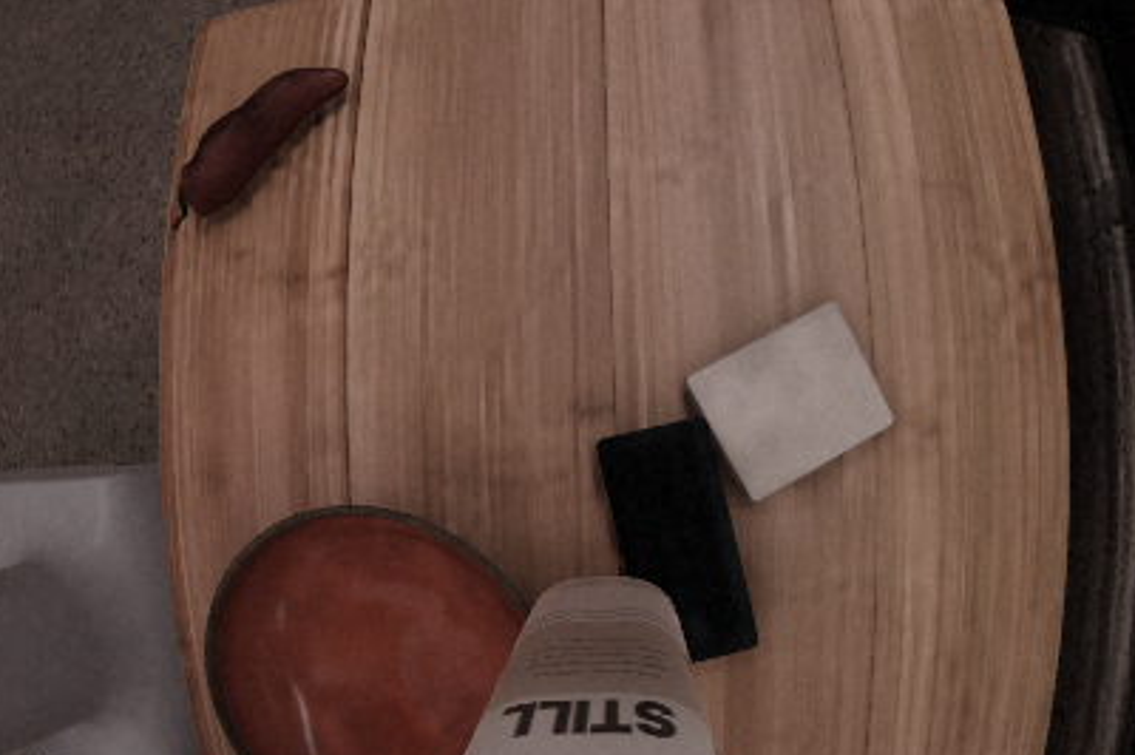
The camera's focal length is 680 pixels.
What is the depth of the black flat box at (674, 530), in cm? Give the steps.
Real size ≈ 13.1 cm
Endpoints: (649, 426), (706, 660)
Size in the image = √((706 - 649)² + (660 - 426)²) = 241 px
Distance = focal length · real size / size in the image = 680 · 13.1 / 241 = 37.0 cm
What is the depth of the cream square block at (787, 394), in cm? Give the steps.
Real size ≈ 7.7 cm
Endpoints: (757, 340), (825, 464)
Size in the image = √((825 - 757)² + (464 - 340)²) = 141 px
Distance = focal length · real size / size in the image = 680 · 7.7 / 141 = 37.1 cm
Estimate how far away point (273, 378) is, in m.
0.379
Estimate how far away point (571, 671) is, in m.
0.150
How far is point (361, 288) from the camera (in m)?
0.380
